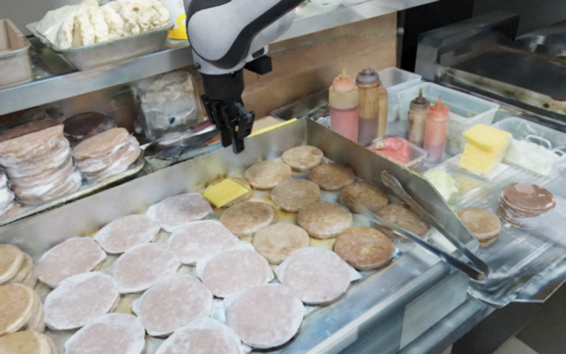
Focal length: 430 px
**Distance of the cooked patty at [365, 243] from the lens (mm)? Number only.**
734

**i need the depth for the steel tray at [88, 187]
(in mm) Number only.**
781

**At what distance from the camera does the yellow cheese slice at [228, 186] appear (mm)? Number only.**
906

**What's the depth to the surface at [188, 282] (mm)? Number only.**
686

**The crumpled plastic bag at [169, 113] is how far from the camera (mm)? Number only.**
1049

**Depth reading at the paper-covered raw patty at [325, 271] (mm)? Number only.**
689

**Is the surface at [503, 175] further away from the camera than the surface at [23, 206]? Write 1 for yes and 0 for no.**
1

